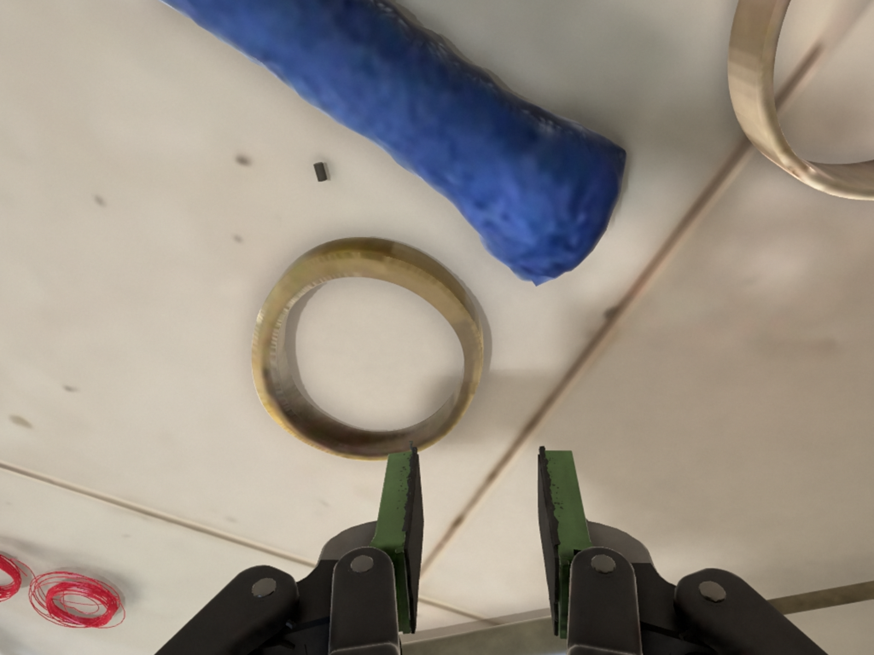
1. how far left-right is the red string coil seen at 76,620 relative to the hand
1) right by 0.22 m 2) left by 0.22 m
2
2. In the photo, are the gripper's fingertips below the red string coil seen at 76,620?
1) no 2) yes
1
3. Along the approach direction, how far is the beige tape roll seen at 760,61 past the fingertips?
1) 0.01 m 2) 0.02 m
2
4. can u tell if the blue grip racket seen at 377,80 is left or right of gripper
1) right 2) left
2
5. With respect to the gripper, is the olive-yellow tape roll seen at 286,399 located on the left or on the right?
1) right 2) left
2
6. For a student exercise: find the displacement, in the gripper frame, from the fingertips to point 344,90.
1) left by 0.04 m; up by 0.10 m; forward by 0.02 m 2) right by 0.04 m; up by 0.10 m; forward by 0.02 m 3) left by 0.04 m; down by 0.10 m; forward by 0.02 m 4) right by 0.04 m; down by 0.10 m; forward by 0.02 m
1
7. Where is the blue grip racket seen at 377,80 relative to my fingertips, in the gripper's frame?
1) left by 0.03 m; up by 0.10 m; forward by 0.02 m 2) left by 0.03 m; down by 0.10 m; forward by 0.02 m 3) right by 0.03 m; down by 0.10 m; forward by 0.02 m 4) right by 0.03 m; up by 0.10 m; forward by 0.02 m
1
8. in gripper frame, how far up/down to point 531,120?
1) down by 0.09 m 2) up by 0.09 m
2
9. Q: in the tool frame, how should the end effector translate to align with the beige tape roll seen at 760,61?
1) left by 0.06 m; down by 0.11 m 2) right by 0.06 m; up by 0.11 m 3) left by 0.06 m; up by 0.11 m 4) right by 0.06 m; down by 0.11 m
2
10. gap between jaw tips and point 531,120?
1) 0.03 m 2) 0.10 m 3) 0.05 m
2
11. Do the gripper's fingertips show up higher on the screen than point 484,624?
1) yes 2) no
1
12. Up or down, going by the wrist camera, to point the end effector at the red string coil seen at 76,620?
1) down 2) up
1
